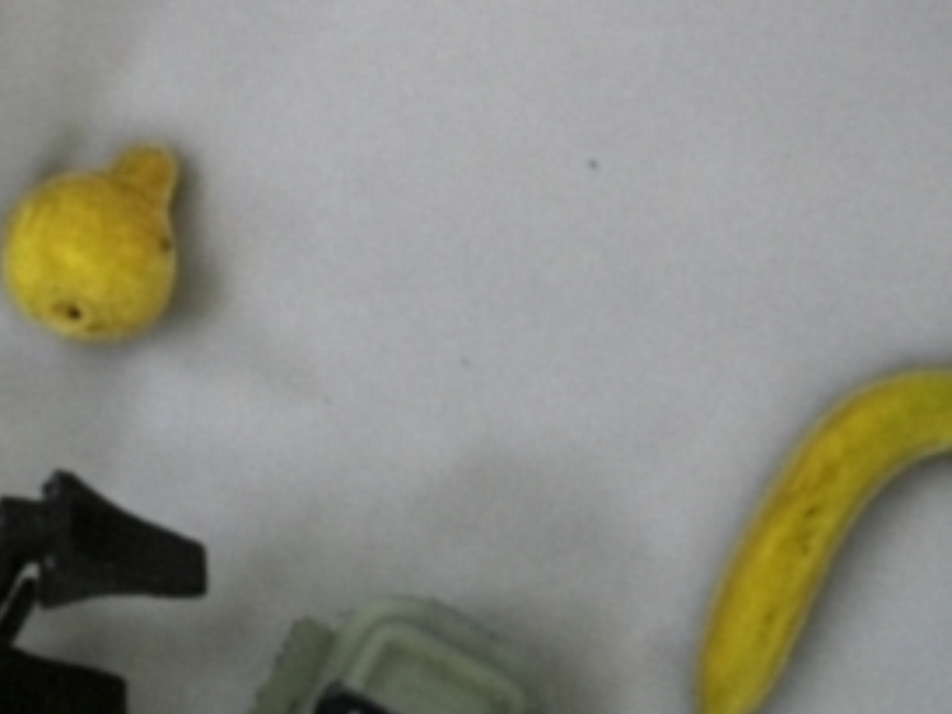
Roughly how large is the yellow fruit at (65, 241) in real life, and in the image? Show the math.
True span ≈ 7.2 cm
Edge pixels: (4, 241), (174, 241)
Span in pixels = 174 − 4 = 170 px
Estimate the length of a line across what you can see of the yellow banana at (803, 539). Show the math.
True span ≈ 16.7 cm
Edge pixels: (696, 684), (929, 371)
Span in pixels = √((929 − 696)² + (684 − 371)²) = 390 px
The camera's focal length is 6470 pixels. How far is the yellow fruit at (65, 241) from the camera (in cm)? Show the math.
Depth = focal length × true span ÷ span in pixels = 6470 × 7.2 ÷ 170 = 274.0 cm
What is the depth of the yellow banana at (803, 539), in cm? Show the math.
Depth = focal length × true span ÷ span in pixels = 6470 × 16.7 ÷ 390 = 277.0 cm
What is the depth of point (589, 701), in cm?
275.6
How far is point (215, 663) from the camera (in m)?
2.759
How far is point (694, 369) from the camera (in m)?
2.785
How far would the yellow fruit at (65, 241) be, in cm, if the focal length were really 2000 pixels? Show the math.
Depth = focal length × true span ÷ span in pixels = 2000 × 7.2 ÷ 170 = 84.7 cm
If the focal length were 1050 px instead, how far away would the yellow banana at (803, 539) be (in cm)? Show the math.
Depth = focal length × true span ÷ span in pixels = 1050 × 16.7 ÷ 390 = 45.0 cm
